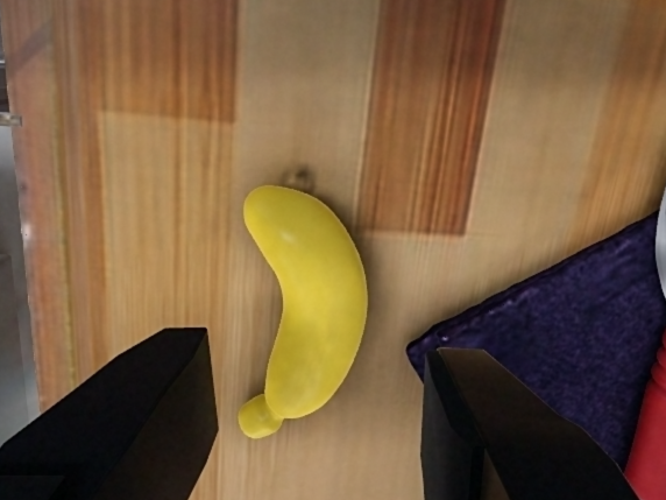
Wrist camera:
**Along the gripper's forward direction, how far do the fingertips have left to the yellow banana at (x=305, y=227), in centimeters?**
1.7

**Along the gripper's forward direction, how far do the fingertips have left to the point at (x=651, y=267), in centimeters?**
4.0

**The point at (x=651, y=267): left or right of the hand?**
right

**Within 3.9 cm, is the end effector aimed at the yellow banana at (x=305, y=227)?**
Yes

